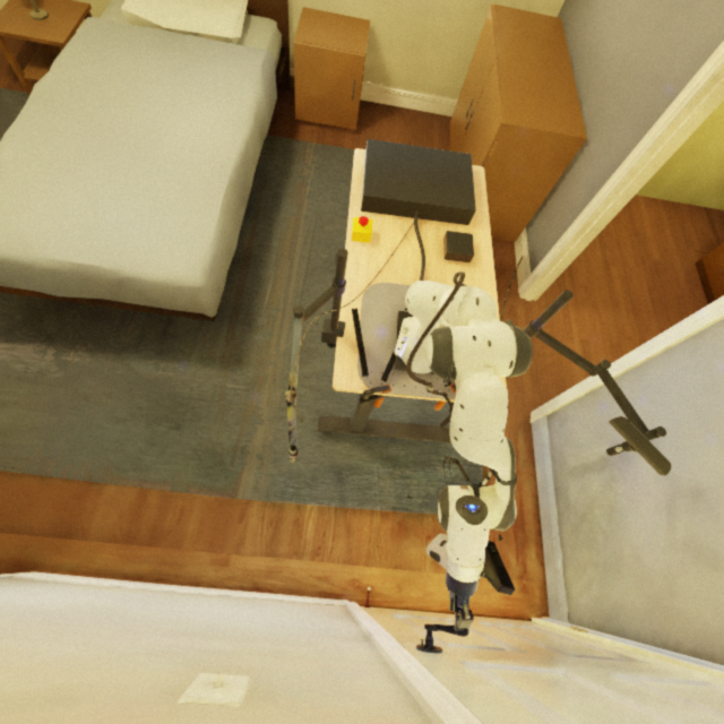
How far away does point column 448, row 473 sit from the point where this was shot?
approx. 212 centimetres
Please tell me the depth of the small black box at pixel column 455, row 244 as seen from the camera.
approx. 170 centimetres
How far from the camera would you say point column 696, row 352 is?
approx. 134 centimetres
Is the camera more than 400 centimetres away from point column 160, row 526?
no
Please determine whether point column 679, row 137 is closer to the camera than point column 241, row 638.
no
